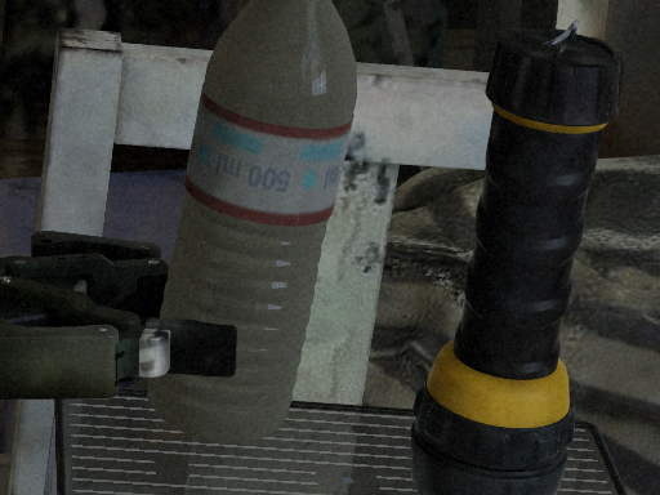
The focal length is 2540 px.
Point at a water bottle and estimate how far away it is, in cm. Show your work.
Pixel: (276, 209)
Opposite edges: (183, 203), (326, 231)
Size in pixels = sqrt((326 - 183)^2 + (231 - 203)^2) = 146 px
Actual size: about 5.9 cm
Depth = focal length * actual size / size in pixels = 2540 * 5.9 / 146 = 102.6 cm
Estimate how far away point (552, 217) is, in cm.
102.0
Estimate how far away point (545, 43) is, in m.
1.018
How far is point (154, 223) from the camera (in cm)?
258.4
